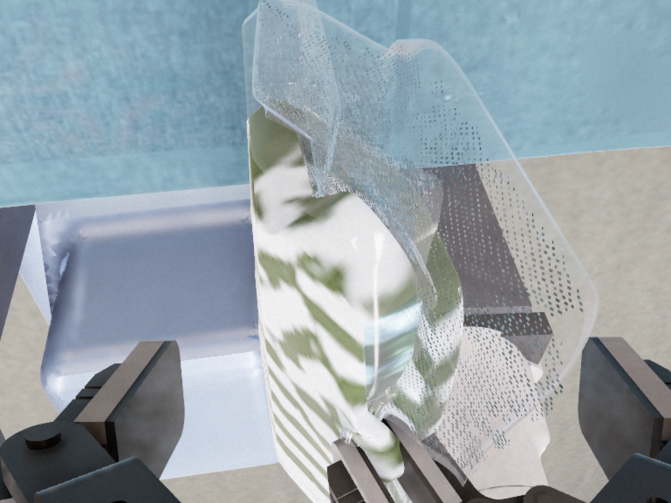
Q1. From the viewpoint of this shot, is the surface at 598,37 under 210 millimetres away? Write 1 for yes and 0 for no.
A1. 0

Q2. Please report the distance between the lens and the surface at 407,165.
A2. 170 millimetres

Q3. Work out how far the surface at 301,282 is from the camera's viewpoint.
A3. 194 millimetres

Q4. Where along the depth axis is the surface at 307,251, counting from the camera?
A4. 185 millimetres

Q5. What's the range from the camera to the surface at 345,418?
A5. 210 millimetres

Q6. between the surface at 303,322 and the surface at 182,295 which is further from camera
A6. The surface at 182,295

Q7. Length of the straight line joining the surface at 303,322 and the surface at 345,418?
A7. 33 millimetres

